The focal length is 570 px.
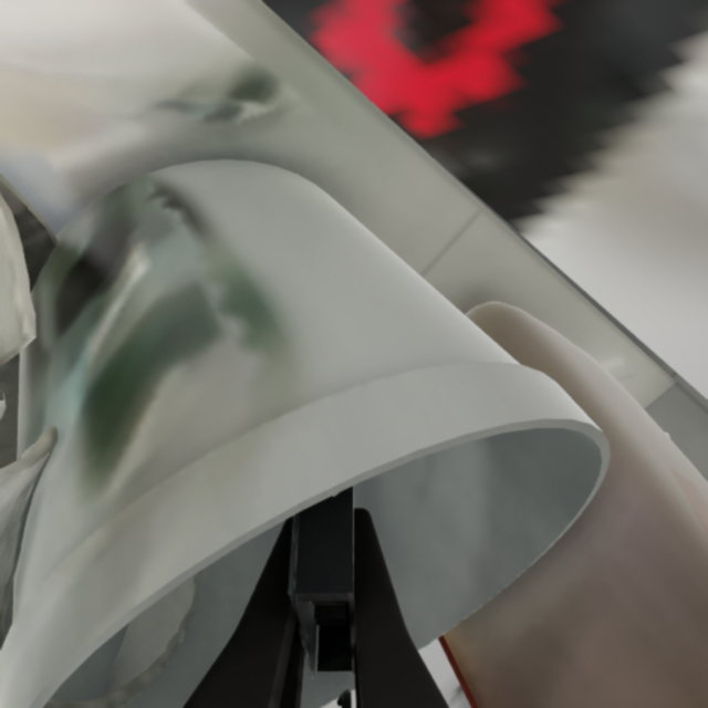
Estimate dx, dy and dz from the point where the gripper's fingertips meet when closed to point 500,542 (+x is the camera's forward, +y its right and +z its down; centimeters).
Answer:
(2.2, 4.3, 1.1)

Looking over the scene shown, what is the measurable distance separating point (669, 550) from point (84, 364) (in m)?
0.133

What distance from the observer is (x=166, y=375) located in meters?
0.080

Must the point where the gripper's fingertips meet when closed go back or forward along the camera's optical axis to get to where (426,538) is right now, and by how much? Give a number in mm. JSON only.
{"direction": "forward", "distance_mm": 35}

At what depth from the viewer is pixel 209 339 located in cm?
8.3

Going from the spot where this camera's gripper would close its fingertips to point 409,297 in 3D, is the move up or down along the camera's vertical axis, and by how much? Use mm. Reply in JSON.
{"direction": "up", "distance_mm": 47}

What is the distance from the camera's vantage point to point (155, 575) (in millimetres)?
61

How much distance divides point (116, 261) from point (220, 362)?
0.039 m

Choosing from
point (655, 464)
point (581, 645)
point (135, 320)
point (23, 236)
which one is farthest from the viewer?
point (655, 464)

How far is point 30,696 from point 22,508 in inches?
1.09

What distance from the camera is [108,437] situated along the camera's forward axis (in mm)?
78

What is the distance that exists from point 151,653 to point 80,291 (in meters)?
0.077

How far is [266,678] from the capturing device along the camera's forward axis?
0.262ft

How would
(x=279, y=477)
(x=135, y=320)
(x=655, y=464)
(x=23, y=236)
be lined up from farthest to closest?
(x=655, y=464), (x=23, y=236), (x=135, y=320), (x=279, y=477)

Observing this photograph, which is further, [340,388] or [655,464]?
[655,464]

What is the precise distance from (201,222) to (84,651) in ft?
0.235

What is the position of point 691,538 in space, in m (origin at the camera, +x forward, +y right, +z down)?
(0.137, 0.082, 0.045)

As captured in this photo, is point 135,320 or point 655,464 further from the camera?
point 655,464

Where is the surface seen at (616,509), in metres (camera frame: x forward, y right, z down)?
(0.140, 0.065, 0.039)

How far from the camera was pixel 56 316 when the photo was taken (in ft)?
0.342

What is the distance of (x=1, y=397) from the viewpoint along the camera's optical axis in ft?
0.282

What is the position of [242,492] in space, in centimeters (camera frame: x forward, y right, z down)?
(6.3, -1.2, 1.5)

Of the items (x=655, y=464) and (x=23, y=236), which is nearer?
(x=23, y=236)

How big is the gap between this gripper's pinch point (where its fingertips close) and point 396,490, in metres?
0.046

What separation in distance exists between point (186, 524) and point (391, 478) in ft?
0.364

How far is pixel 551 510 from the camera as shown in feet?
0.432

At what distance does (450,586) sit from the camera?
152 millimetres
